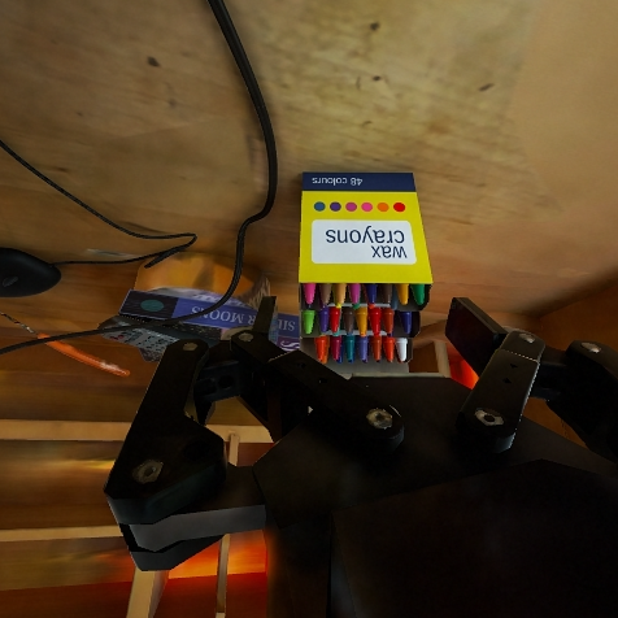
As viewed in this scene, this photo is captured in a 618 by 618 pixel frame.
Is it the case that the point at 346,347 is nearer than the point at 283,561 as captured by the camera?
No

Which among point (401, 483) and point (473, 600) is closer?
point (473, 600)

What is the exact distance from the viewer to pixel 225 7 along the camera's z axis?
12.9cm

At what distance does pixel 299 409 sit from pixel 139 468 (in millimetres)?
49

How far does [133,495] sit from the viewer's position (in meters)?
0.060

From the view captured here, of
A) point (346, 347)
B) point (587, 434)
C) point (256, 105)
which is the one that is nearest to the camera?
point (587, 434)

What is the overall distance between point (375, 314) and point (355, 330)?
0.80 inches

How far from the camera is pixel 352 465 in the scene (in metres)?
0.069

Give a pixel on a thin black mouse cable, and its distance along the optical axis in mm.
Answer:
(11,152), 190 mm

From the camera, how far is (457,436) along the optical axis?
0.076 metres

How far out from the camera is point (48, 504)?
38.7 cm

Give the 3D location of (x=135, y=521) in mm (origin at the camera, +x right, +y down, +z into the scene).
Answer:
(-34, 42, 62)

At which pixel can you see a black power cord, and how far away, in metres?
(230,38), 0.138 metres

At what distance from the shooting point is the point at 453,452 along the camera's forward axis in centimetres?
7.2

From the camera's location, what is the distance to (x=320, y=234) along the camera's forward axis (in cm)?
18.6

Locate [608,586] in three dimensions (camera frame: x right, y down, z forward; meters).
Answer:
(0.028, 0.026, 0.030)

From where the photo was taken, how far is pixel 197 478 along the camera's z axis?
0.065 m

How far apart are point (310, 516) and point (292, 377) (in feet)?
0.113

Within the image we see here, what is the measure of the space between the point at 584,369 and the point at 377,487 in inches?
3.61
